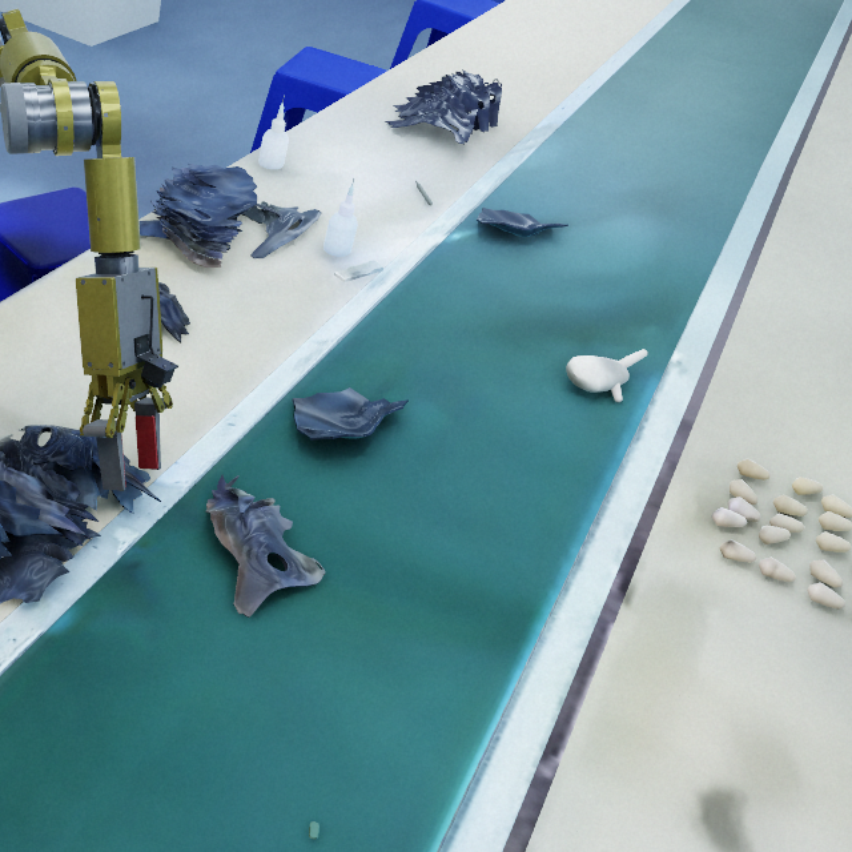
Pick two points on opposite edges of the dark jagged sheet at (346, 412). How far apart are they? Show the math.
Real span ≈ 12.4 cm
Edges: (293, 416), (396, 410)
Span in pixels = √((396 − 293)² + (416 − 410)²) = 103 px
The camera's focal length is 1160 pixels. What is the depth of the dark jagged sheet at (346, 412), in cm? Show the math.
Distance from the camera = focal length × real span / span in pixels = 1160 × 12.4 / 103 = 139.7 cm
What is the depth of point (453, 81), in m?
2.181
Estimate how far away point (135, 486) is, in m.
1.161
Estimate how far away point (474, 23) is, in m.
2.749
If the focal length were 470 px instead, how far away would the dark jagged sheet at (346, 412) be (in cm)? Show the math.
Distance from the camera = focal length × real span / span in pixels = 470 × 12.4 / 103 = 56.6 cm
